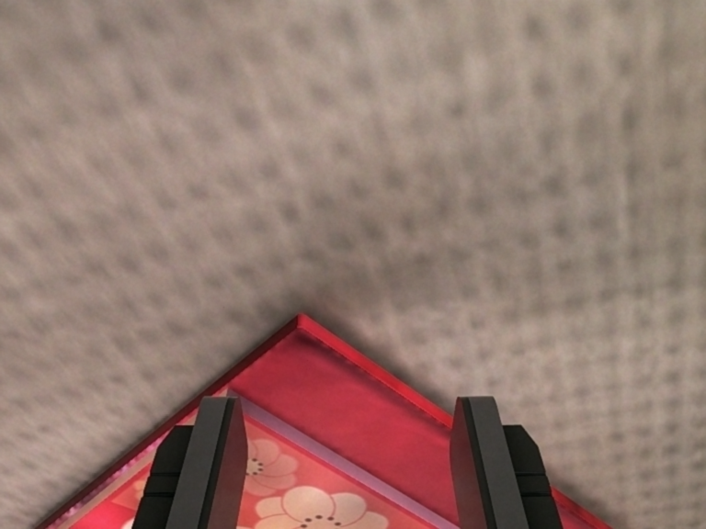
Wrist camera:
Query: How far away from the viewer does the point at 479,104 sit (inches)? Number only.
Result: 4.7
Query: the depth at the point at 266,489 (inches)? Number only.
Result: 7.0
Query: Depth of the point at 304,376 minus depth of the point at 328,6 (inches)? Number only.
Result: 1.8
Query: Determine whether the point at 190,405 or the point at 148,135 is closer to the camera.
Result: point at 148,135
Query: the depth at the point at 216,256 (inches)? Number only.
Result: 5.6
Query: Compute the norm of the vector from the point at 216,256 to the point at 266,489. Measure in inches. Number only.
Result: 3.0
